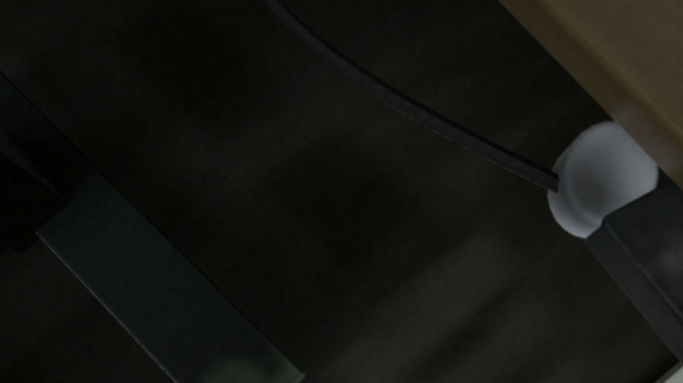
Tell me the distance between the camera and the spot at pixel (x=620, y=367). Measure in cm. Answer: 66cm
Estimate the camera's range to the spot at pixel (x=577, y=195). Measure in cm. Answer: 13cm
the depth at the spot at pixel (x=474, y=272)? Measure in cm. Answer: 71cm
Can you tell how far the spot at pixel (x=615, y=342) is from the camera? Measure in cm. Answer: 67cm
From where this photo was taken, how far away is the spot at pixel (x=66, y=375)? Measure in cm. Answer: 69cm
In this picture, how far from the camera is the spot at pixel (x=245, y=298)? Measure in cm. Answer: 71cm
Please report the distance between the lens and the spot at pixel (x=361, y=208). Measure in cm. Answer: 74cm
